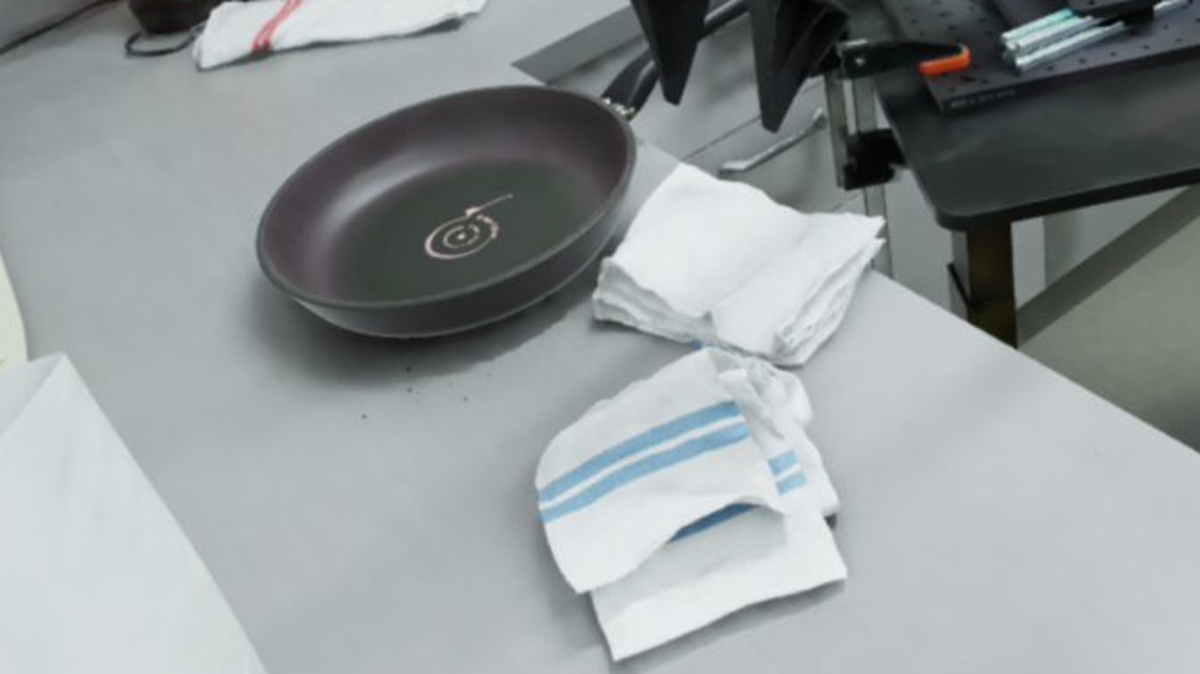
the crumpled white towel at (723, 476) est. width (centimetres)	17
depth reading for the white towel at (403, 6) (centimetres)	147
